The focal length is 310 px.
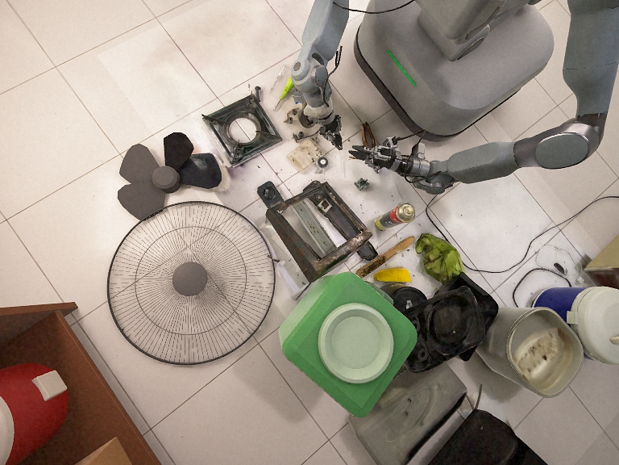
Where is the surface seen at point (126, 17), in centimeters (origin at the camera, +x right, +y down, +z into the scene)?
(-70.7, -82.8, 118.5)

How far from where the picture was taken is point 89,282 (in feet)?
3.31

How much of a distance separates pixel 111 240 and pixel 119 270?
103 mm

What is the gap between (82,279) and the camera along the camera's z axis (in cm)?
100.7

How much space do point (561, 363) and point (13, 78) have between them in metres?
2.11

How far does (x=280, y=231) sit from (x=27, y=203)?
85.0cm

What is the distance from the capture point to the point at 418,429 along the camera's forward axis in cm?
94.4

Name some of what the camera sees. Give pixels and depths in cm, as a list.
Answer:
- black fan rotor (172,176): 104.6 cm
- black plastic housing (457,312): 105.8 cm
- wire fan guard (183,278): 97.5 cm
- green container (325,326): 71.4 cm

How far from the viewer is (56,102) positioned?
1094mm

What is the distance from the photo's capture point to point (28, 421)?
27.31 inches

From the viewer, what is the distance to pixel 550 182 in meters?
1.30

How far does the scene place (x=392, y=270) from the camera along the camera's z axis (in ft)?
3.65

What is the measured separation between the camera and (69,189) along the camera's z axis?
3.446 feet

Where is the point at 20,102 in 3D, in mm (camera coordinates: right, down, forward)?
(-1014, -457, 1079)

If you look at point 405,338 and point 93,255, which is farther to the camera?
point 93,255

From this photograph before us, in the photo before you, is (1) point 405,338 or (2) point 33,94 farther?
(2) point 33,94

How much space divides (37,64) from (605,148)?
233.0cm

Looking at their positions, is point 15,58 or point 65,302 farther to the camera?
point 15,58
